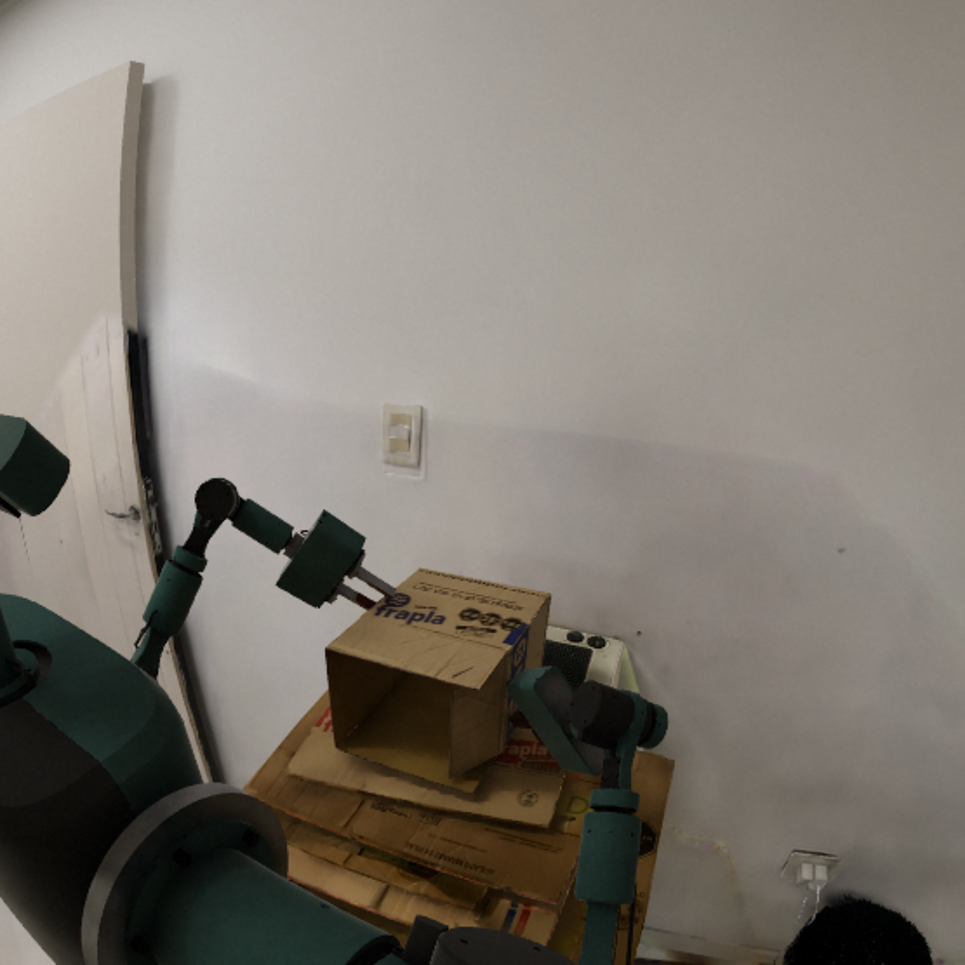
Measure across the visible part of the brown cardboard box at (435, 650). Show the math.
True size ≈ 31.6 cm
Edge pixels: (396, 770), (460, 575)
Size in pixels = √((460 - 396)² + (770 - 575)²) = 205 px
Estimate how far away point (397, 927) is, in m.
0.771
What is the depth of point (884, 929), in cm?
116.8
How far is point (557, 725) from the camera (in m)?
0.790
